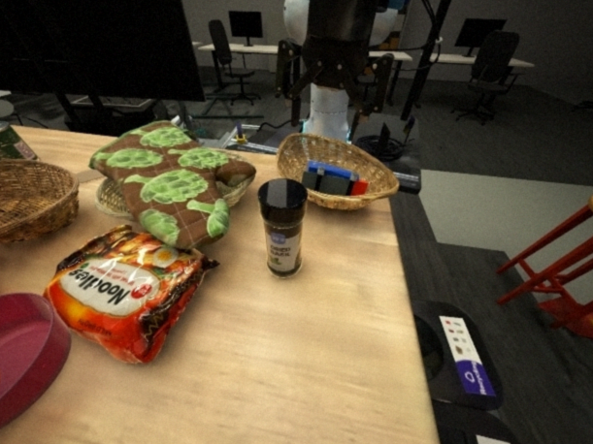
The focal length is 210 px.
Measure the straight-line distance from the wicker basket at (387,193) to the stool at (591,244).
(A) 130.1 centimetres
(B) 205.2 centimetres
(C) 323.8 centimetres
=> A
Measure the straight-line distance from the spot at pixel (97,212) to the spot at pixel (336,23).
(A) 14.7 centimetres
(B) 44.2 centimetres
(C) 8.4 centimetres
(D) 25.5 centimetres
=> B
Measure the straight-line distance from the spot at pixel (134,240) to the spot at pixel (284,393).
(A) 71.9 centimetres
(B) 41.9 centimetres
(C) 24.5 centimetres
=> C
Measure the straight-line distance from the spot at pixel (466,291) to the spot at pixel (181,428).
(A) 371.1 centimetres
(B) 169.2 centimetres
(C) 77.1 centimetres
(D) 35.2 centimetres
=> B
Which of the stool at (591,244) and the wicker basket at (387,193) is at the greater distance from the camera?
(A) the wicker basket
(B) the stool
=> B
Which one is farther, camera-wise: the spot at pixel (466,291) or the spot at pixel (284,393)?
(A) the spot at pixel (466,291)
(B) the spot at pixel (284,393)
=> A
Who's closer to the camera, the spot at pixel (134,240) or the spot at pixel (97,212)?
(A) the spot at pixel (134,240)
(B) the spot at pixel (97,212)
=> A
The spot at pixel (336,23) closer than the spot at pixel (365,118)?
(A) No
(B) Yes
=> B
